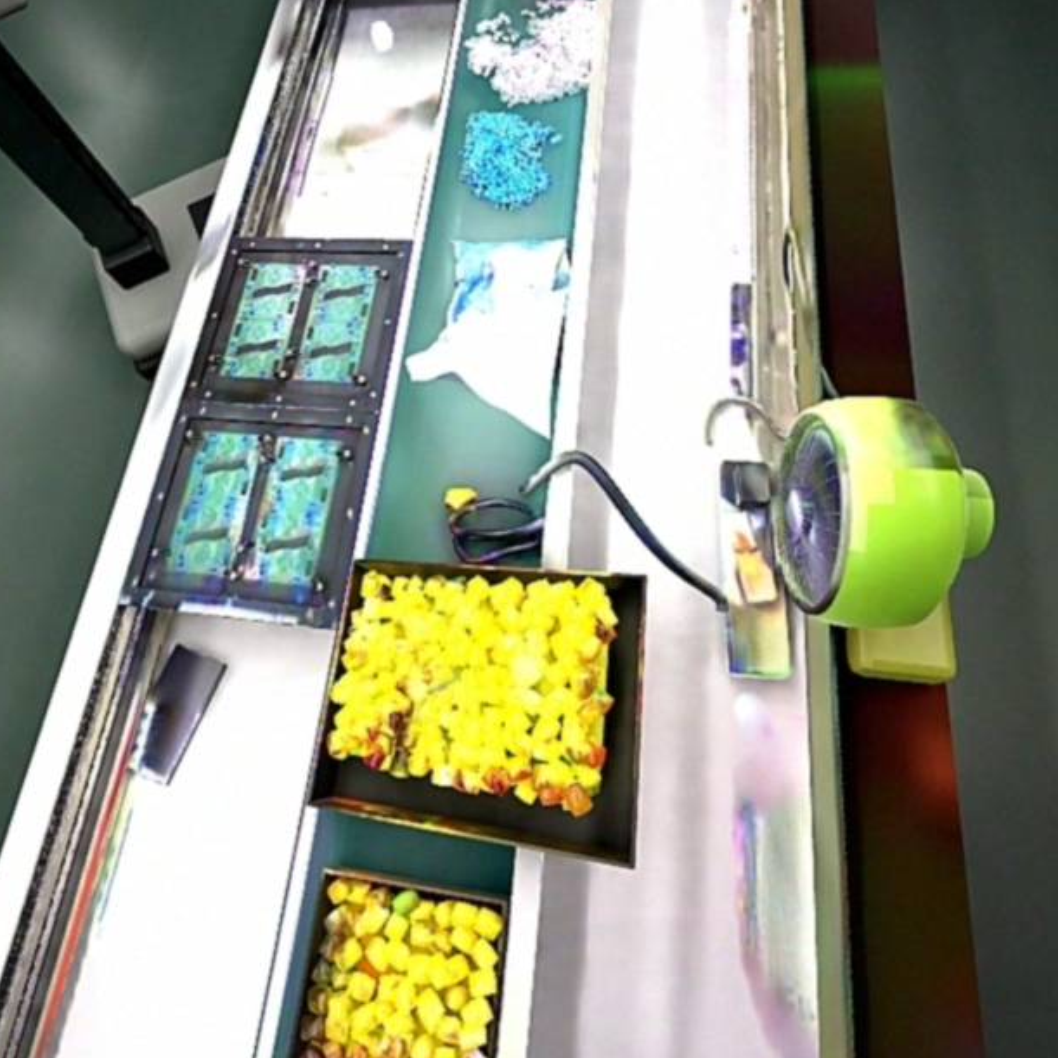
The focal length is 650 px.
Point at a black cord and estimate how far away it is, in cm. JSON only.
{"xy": [572, 454], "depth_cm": 68.9}
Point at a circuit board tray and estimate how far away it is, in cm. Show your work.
Position in the image: (253, 513)
Endpoints: (227, 617), (269, 407)
Span in pixels = √((269 − 227)² + (617 − 407)²) = 214 px
Actual span ≈ 25.9 cm
Depth = focal length × actual span ÷ span in pixels = 650 × 25.9 ÷ 214 = 78.7 cm
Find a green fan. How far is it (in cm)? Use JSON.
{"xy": [903, 490], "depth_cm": 44.8}
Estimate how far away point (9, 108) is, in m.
1.213
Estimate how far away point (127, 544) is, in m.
0.768
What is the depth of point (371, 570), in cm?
70.2
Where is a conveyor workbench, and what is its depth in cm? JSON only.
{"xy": [225, 208], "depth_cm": 93.2}
